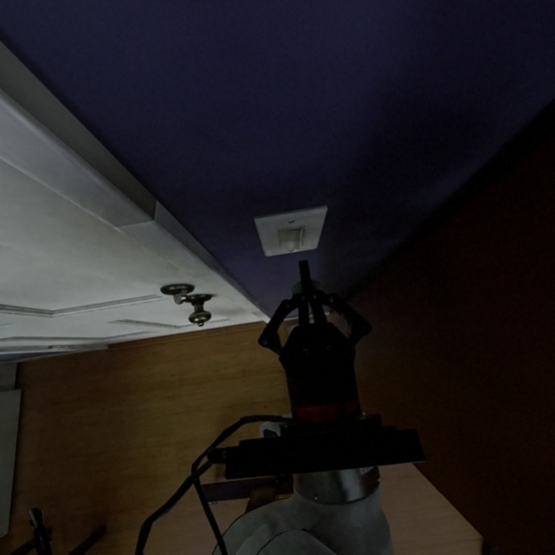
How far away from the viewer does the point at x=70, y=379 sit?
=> Around 59.3 inches.
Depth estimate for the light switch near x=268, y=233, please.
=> Around 12.4 inches.
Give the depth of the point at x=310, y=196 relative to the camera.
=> Around 10.3 inches.
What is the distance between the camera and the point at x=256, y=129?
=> Around 6.7 inches.
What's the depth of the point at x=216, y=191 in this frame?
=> Around 9.0 inches.
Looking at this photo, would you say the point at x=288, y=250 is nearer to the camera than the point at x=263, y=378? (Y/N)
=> Y.
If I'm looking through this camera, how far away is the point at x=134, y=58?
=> Around 4.8 inches.
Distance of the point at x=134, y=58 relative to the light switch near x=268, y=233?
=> Around 8.2 inches.
